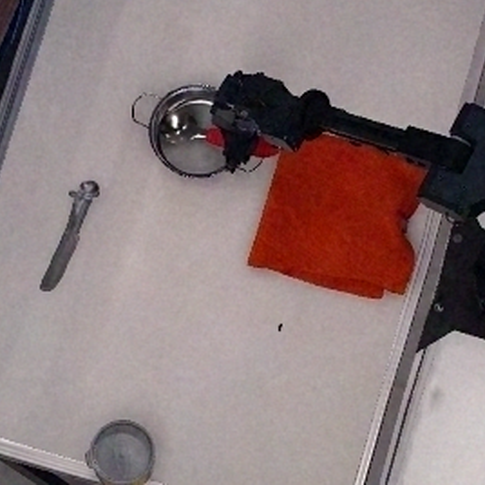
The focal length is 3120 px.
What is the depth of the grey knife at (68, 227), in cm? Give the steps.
Physical span ≈ 12.5 cm
Edges: (41, 291), (89, 181)
Span in the image = sqrt((89 - 41)^2 + (291 - 181)^2) = 120 px
Depth = focal length * physical span / span in the image = 3120 * 12.5 / 120 = 325.0 cm
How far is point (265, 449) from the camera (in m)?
3.16
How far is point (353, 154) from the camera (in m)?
3.23
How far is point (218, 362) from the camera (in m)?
3.18
